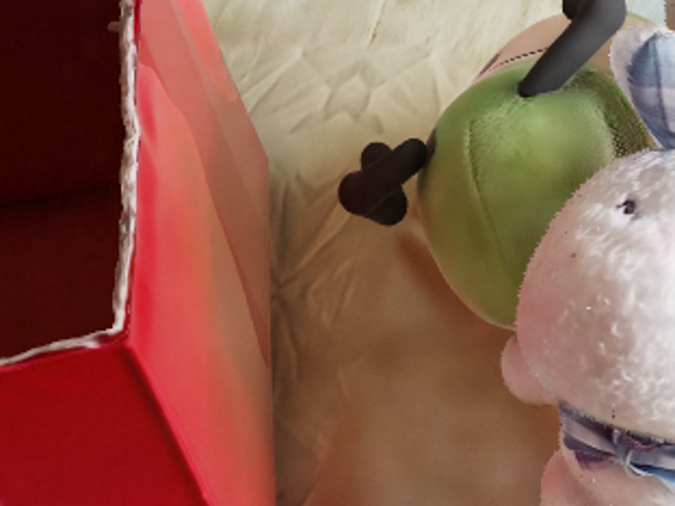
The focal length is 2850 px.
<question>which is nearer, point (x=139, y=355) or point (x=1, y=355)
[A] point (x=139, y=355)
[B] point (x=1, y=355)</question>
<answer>[A]</answer>
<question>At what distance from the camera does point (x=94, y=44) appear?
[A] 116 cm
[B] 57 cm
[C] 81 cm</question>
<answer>[C]</answer>
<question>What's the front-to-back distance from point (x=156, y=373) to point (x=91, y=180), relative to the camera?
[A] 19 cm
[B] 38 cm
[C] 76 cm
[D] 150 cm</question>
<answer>[A]</answer>
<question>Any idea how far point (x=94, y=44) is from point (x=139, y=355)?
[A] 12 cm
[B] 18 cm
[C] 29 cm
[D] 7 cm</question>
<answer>[B]</answer>
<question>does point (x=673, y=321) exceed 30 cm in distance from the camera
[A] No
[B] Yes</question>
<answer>[B]</answer>
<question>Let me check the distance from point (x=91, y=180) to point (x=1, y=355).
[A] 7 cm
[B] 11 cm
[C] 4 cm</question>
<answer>[A]</answer>
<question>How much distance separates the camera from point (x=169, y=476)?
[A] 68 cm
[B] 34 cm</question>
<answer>[A]</answer>
